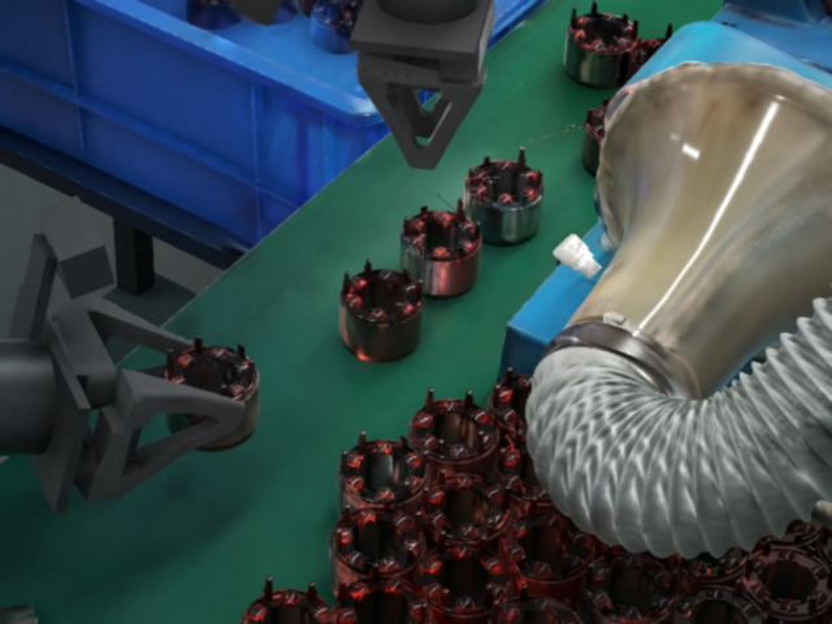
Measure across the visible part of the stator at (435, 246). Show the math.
Actual size ≈ 4.9 cm
Edges: (399, 244), (480, 250)
Size in pixels = √((480 - 399)² + (250 - 244)²) = 81 px
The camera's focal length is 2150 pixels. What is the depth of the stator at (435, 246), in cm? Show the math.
Depth = focal length × actual size / size in pixels = 2150 × 4.9 / 81 = 130.1 cm
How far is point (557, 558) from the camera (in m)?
1.120
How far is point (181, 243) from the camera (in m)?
1.605
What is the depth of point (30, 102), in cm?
164.8
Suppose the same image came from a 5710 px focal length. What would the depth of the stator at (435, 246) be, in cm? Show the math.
Depth = focal length × actual size / size in pixels = 5710 × 4.9 / 81 = 345.4 cm
